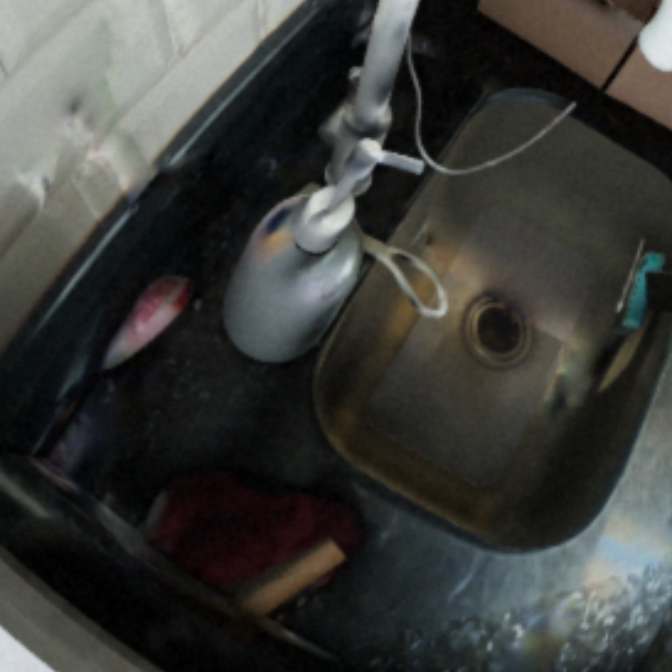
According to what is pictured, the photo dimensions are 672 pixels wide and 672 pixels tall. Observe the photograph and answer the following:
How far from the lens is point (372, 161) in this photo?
13.36 inches

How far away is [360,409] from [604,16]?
0.49 m

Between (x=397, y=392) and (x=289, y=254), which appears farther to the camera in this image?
(x=397, y=392)

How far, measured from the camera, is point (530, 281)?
2.394 feet

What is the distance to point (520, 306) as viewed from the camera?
72.3cm

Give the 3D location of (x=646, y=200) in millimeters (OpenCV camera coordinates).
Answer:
(368, -152, 654)

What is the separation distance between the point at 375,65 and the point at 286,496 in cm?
32.9

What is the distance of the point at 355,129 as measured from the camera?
1.517ft

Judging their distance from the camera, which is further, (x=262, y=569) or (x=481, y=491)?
(x=481, y=491)

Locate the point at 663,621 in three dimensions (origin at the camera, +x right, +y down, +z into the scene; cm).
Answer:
(28.3, 27.0, 46.5)

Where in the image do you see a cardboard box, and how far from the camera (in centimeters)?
(582,48), 56.6 centimeters

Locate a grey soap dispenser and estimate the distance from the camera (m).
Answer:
[276, 291], 0.421 m

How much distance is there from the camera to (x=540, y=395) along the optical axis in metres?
0.69

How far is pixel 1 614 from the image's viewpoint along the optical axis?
278 mm

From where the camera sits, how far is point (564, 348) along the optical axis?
2.319ft

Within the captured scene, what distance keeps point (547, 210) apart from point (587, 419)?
27.4 cm

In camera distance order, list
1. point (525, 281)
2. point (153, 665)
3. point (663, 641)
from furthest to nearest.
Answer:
point (525, 281) > point (663, 641) > point (153, 665)

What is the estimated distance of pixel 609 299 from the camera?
718mm

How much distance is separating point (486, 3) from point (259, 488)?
0.55 meters
